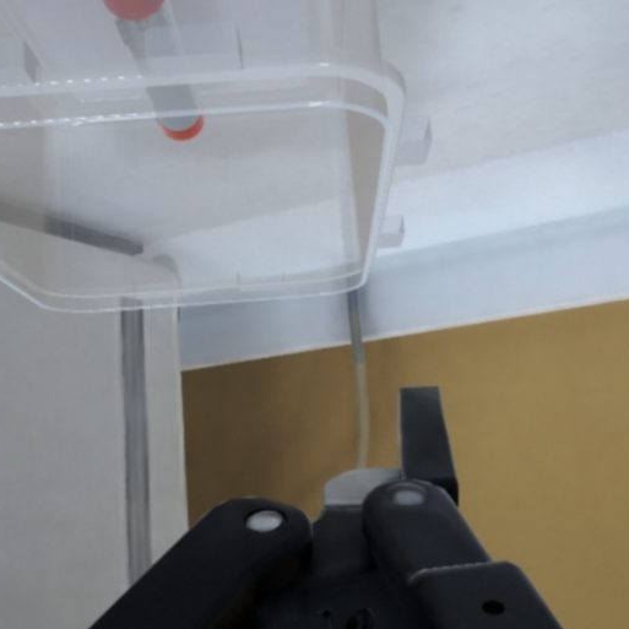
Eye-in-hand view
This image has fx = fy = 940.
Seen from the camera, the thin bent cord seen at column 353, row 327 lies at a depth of 601 millimetres.
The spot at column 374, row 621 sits 118 millimetres from the camera.
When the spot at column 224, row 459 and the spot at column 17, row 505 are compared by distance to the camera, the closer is the spot at column 17, row 505.
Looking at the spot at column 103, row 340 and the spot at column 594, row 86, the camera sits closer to the spot at column 594, row 86.
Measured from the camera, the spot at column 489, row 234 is 580 millimetres away.
